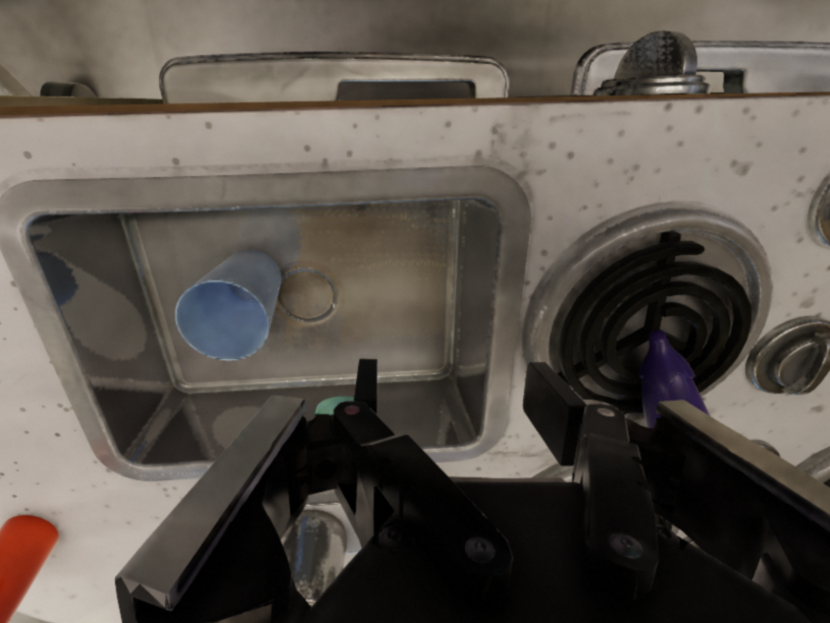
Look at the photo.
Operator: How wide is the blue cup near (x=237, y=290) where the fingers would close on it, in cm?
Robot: About 4.8 cm across.
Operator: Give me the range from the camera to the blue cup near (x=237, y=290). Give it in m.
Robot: That's 0.283 m.
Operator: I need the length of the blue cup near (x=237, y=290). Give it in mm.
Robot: Roughly 71 mm.
